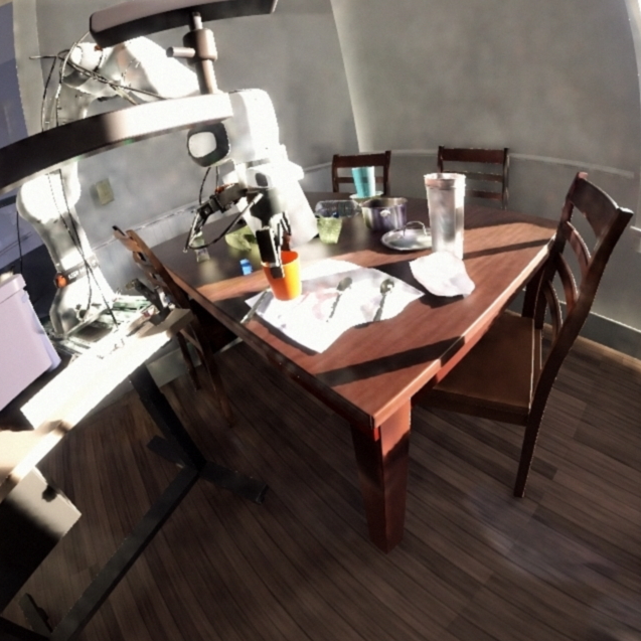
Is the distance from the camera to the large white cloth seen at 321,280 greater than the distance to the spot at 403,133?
no
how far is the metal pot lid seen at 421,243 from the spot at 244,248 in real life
around 55.0 centimeters
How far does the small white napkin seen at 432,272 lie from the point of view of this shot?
around 66.7 centimeters
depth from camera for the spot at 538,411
around 64.7 centimeters
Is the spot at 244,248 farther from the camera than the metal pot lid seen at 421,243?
yes
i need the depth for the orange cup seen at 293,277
around 62.1 centimeters
